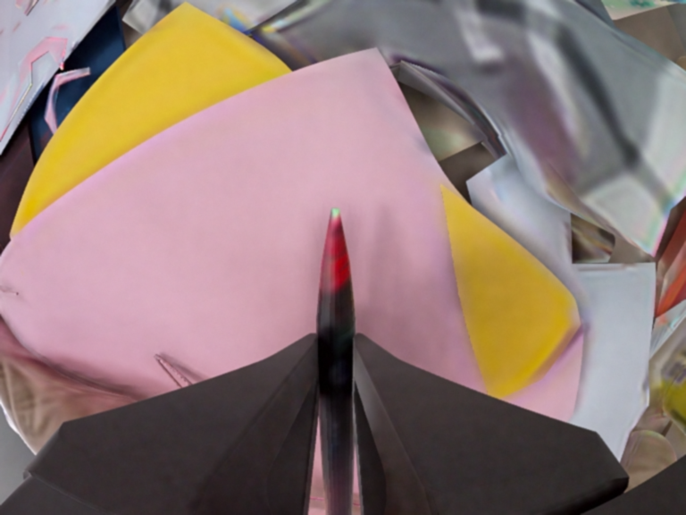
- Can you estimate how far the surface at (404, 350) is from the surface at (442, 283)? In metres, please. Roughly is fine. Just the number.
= 0.03
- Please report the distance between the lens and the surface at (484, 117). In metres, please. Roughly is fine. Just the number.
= 0.09
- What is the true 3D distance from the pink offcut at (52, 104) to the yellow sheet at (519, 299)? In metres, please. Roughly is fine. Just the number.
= 0.21
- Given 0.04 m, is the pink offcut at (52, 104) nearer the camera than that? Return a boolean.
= false
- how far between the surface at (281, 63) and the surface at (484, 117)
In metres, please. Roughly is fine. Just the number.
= 0.07
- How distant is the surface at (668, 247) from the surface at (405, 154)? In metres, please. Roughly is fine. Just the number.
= 0.20
